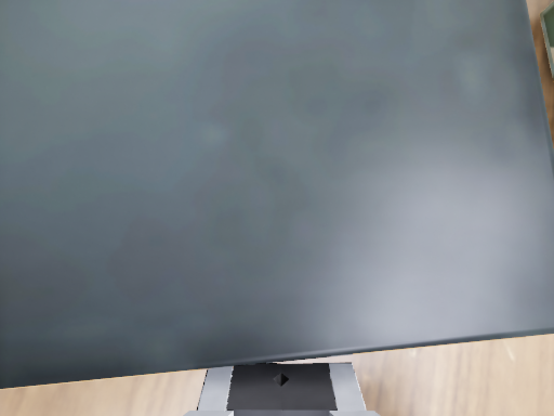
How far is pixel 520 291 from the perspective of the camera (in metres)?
0.086

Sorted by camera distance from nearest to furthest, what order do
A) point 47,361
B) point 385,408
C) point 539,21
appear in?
point 47,361 → point 385,408 → point 539,21

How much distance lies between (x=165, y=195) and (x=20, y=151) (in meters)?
0.030

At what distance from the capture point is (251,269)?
86mm

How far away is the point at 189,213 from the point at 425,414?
0.145 m

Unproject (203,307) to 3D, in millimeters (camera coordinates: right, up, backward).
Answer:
(-14, -18, -85)

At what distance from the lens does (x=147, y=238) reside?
86 millimetres

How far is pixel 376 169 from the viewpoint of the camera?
0.291 feet

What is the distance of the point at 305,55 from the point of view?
92 mm

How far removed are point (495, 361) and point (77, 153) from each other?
0.592ft

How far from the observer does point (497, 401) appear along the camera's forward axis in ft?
0.611

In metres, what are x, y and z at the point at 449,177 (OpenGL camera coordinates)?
(0.034, 0.006, -0.089)

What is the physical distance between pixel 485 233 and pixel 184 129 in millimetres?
61

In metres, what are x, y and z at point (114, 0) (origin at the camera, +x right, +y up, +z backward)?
(-0.033, 0.042, -0.093)

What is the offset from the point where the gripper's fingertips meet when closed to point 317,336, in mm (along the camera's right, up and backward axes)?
(7, 15, 13)

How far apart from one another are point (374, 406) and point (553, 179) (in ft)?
0.408

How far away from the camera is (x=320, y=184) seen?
88mm

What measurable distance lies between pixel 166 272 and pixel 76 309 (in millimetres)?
18

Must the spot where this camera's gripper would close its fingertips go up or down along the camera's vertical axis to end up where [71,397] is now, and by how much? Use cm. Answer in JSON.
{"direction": "down", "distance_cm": 3.0}

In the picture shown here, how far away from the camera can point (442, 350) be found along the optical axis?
0.617 ft

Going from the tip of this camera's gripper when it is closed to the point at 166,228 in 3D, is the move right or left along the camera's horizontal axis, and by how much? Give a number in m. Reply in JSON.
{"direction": "left", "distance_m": 0.022}

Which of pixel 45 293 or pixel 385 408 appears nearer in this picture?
pixel 45 293

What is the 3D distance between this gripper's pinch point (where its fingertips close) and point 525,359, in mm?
142

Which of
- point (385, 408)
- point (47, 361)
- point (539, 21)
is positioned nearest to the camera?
point (47, 361)

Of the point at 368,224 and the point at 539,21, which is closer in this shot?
the point at 368,224

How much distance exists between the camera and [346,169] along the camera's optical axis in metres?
0.089

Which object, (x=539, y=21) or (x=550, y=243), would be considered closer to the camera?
(x=550, y=243)
